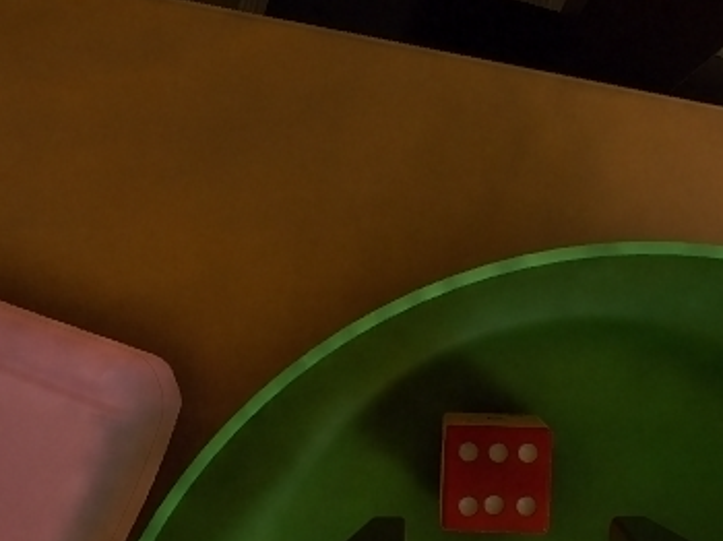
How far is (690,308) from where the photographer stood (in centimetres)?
11.2

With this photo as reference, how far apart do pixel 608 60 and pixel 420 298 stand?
0.65 meters

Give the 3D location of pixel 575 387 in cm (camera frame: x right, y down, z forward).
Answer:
(3.3, 1.8, 13.4)

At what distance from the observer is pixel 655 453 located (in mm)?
133

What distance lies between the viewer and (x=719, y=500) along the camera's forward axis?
5.18 inches

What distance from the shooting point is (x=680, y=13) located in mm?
558

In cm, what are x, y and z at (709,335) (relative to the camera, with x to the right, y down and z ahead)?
(5.0, 0.9, 12.4)

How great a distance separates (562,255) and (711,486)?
0.06m

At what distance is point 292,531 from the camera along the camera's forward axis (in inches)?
5.24

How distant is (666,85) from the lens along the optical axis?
0.70m

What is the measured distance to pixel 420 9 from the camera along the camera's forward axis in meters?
0.78

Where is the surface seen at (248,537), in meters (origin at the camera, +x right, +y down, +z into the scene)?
(-0.015, 0.036, 0.118)

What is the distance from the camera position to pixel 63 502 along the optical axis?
112 millimetres

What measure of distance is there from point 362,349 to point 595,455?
5.3 cm

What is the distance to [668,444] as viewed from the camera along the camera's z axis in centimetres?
13.3

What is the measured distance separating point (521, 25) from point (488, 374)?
2.257ft
